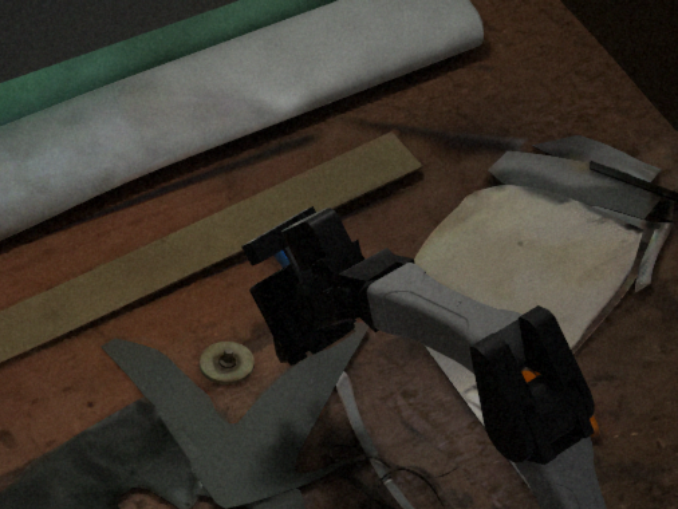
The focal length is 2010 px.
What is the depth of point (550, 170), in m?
2.662
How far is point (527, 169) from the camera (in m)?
2.664
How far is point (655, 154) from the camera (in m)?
2.701
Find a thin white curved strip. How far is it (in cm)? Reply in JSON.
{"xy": [349, 391], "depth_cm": 240.6}
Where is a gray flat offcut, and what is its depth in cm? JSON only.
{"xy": [558, 148], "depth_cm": 270.0}
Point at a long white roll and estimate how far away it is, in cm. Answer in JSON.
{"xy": [18, 156], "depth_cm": 260.1}
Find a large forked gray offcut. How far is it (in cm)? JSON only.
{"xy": [271, 440], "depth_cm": 235.4}
